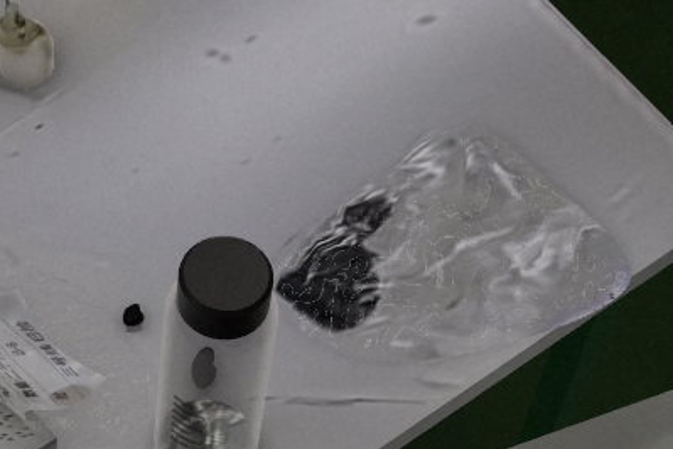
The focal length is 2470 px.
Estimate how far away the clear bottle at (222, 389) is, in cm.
156.4
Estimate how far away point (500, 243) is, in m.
1.776
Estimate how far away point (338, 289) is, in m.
1.756
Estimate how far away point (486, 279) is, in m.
1.765
